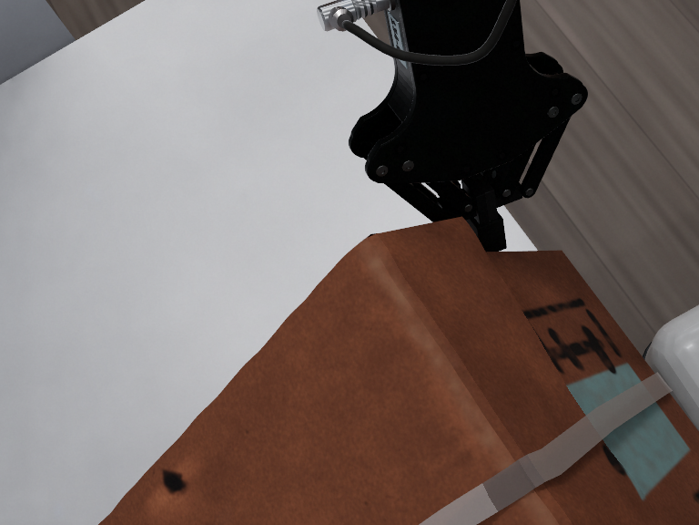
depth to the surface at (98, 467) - 61.1 cm.
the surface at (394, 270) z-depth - 31.9 cm.
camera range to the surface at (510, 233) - 62.1 cm.
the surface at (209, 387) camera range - 61.7 cm.
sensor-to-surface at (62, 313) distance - 65.4 cm.
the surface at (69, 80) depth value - 72.5 cm.
